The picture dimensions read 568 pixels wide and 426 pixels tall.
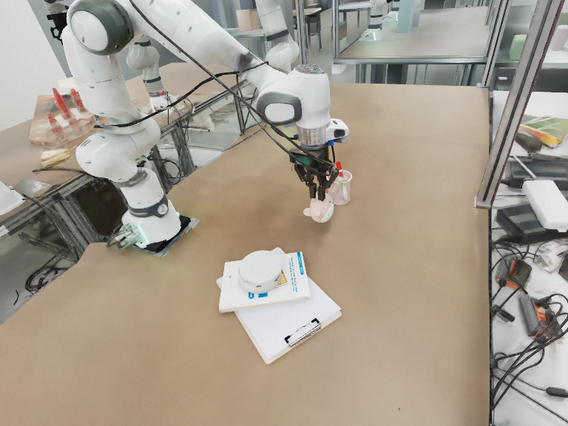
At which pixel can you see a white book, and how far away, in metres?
[286, 288], 0.854 metres

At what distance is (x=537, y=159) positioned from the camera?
1.23 m

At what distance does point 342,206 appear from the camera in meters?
1.14

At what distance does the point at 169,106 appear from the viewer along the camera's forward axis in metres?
0.85

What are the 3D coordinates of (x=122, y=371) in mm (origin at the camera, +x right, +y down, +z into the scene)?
(-377, 370, 742)

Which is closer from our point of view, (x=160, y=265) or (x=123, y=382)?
(x=123, y=382)

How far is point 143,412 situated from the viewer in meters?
0.67

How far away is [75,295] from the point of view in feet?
3.10

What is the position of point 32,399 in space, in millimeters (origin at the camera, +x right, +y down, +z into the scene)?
(-564, 419, 714)

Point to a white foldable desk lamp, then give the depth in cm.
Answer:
[268,275], 84.0 cm

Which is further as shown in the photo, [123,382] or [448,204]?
[448,204]

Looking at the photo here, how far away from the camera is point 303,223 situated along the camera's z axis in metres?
1.09

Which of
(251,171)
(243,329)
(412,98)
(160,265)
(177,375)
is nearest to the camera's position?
(177,375)

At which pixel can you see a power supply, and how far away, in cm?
(515, 226), 93.0 cm

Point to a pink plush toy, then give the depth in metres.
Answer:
[316, 213], 0.962 metres

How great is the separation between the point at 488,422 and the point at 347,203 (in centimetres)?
72.2

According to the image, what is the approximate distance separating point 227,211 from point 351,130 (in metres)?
0.82

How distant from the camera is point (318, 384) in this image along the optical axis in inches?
26.40

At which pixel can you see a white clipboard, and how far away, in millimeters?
[313, 313], 802 millimeters

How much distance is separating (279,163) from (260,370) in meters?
0.93

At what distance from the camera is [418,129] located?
5.068 ft

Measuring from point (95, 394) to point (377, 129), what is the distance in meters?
1.50

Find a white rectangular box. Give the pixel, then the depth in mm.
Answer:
(553, 211), 908 mm
